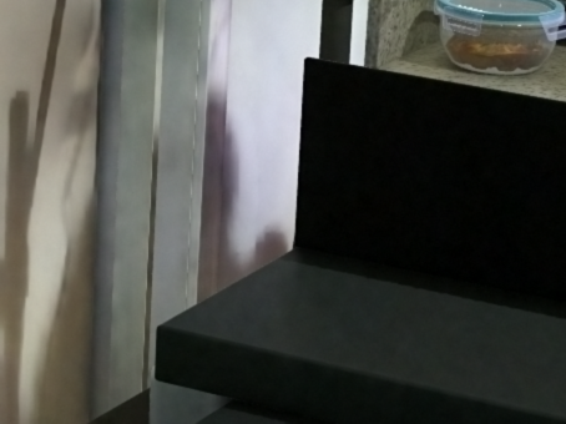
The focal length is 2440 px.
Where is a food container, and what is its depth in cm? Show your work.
Pixel: (480, 53)
Endpoints: (440, 35), (549, 55)
Apparent span = √((549 - 440)² + (55 - 35)²) = 111 px
Real span ≈ 14.0 cm
Depth = focal length × real span / apparent span = 2440 × 14.0 / 111 = 307.7 cm
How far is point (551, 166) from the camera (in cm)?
212.3
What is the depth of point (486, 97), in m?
2.135
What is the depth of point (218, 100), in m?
2.697
